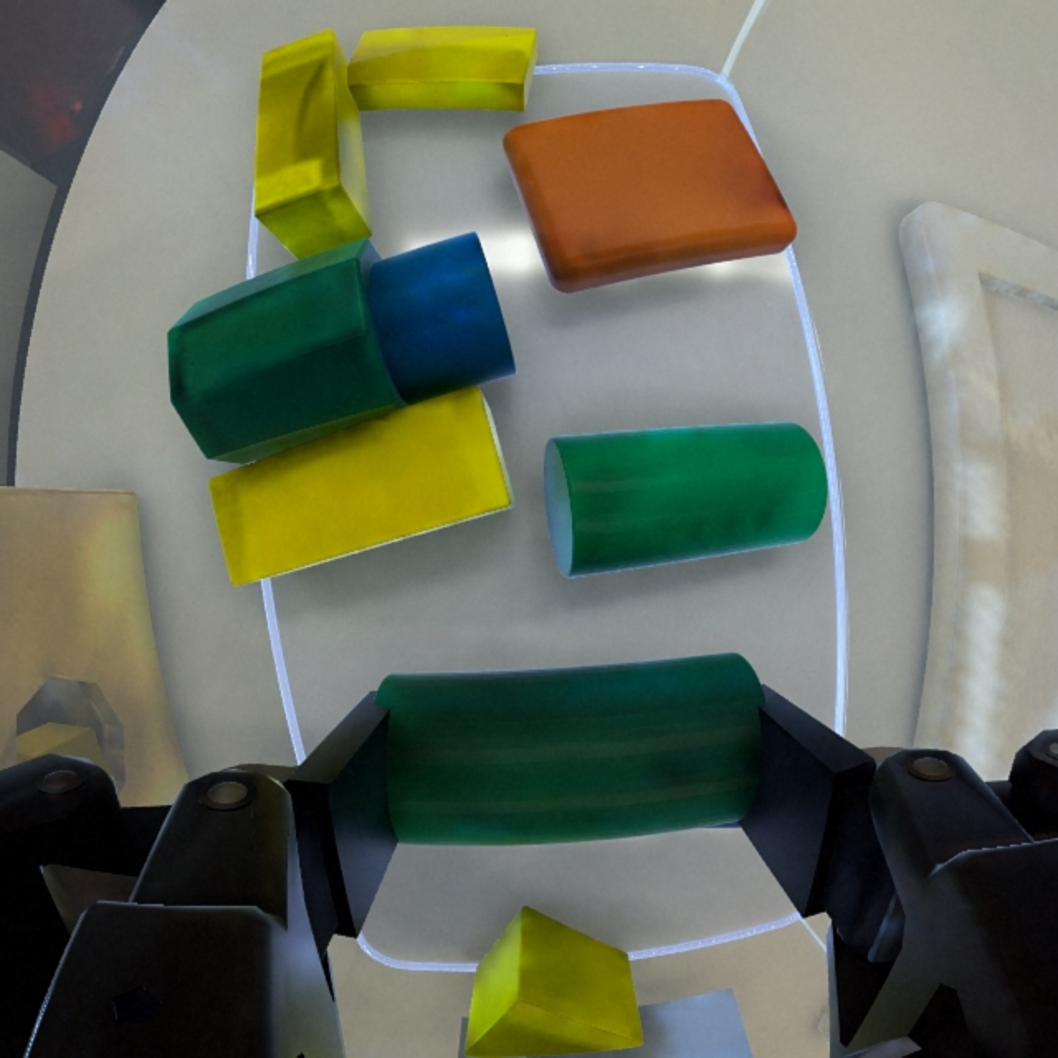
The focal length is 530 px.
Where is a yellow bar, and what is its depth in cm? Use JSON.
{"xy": [351, 508], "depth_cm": 10.3}
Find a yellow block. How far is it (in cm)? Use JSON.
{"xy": [300, 113], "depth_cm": 9.6}
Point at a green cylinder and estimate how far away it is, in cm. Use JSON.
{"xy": [705, 708], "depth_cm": 7.1}
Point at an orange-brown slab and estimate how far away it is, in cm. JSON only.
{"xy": [643, 205], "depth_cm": 10.7}
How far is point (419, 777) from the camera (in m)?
0.07
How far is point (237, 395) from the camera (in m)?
0.09
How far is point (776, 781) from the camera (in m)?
0.06
